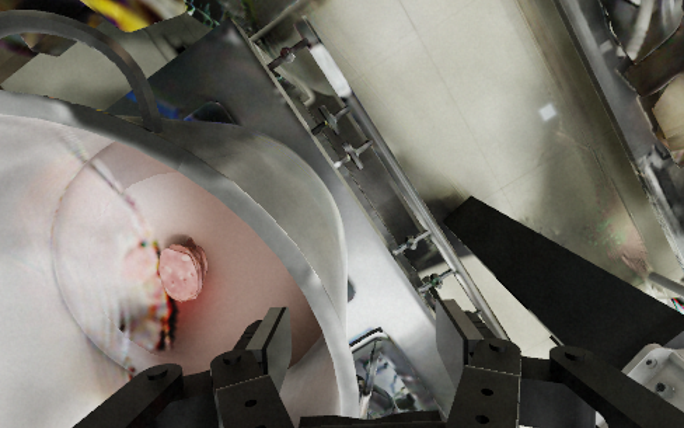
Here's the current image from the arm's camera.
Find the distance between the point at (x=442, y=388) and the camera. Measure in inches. around 23.2 in
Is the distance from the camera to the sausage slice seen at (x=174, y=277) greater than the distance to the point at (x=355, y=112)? no
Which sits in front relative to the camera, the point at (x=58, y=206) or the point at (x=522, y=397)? the point at (x=522, y=397)
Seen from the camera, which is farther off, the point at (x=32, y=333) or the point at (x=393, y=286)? the point at (x=393, y=286)
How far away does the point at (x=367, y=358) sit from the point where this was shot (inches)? around 29.6 in
